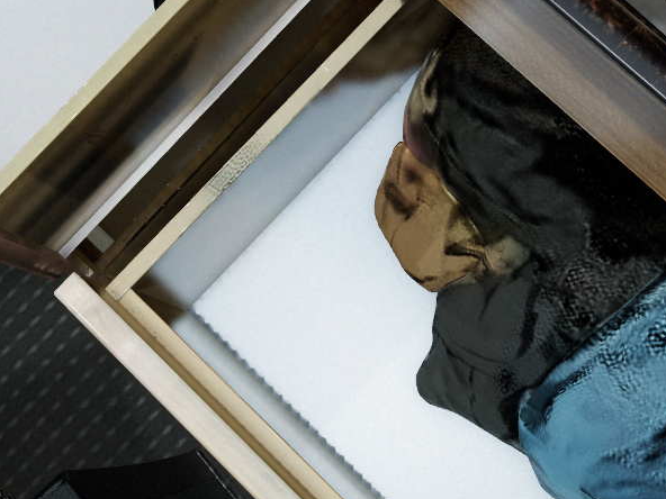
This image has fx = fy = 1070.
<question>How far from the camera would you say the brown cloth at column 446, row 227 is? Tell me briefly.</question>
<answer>Estimated at 785 mm.</answer>
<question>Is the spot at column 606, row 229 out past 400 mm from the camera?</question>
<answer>yes</answer>
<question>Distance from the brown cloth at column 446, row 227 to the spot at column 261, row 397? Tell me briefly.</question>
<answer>Around 182 mm.</answer>
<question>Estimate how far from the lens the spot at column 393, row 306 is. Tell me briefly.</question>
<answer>I'd estimate 812 mm.</answer>
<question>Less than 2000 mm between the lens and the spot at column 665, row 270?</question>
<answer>yes</answer>
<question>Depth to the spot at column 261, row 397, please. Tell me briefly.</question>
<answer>Estimated at 746 mm.</answer>
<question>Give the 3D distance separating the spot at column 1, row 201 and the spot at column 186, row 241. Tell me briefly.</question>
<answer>My estimate is 129 mm.</answer>
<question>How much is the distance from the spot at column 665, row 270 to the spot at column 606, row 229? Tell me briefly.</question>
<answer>The distance is about 48 mm.</answer>
